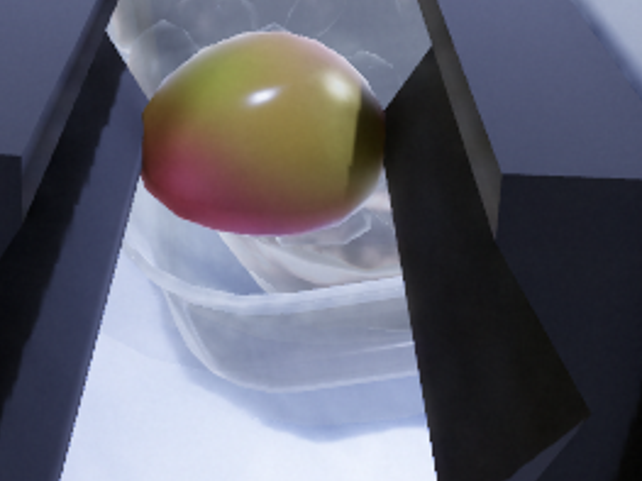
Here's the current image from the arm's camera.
> How far is the olive @ [216, 123] from where the picture was taken? Tell me briefly.
It's 12.2 cm away.
> Which is closer to where the photo was taken from, the point at [15, 382] or the point at [435, 267]? Tell me briefly.
the point at [15, 382]
> Is the point at [452, 262] less than 20 cm out from the lens? Return a boolean.
true
> What's the as-the-crow-flies distance from the point at [91, 23] to the olive @ [216, 123]? Tell me briefly.
Estimated: 3.6 cm.
> How far does the camera sit from the point at [477, 54]? Tell me briefly.
Estimated at 8.1 cm.
> How far is the point at [533, 360] to the point at [477, 54]? Tell me briefly.
I'd say 1.5 cm.
